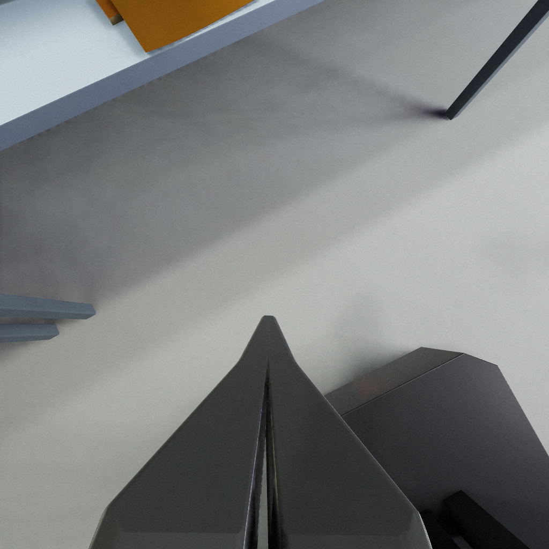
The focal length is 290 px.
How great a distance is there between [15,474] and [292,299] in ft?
3.274

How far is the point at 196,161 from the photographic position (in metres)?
1.058

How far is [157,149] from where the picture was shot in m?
1.063

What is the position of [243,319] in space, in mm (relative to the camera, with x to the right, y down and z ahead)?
(-103, 150, 962)

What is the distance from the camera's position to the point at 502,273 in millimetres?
1006

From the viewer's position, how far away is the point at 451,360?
28.40 inches

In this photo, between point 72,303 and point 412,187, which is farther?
point 412,187

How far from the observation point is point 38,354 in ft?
3.049

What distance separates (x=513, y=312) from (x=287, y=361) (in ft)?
4.023

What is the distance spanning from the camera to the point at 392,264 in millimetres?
1004

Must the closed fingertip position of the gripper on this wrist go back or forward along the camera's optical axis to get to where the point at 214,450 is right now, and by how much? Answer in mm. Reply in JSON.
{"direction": "back", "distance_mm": 64}

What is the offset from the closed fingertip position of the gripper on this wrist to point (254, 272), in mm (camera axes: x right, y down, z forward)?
(-65, -27, 878)

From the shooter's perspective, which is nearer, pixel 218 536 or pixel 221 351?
pixel 218 536

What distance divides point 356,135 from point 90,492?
4.873ft

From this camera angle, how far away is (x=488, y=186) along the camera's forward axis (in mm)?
1063

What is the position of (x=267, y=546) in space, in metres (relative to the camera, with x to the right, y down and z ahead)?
(-0.021, 0.804, 0.848)

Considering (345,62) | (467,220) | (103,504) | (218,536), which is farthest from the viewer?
(345,62)

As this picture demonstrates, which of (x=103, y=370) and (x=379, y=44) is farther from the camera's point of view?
(x=379, y=44)

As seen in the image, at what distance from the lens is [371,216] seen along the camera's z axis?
3.392 feet

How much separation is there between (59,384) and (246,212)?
0.828 meters

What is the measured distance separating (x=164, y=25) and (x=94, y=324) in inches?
36.54

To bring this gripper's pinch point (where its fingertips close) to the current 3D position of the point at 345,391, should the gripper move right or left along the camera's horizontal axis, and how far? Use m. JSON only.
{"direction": "right", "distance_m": 0.210}

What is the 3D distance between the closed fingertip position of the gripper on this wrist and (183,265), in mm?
933

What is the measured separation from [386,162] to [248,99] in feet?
1.900

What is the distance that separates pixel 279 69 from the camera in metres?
1.133

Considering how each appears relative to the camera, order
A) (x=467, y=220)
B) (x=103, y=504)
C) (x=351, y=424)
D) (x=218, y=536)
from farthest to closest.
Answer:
(x=467, y=220)
(x=103, y=504)
(x=351, y=424)
(x=218, y=536)

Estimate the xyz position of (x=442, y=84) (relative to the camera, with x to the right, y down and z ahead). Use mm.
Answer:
(666, -751, 1135)
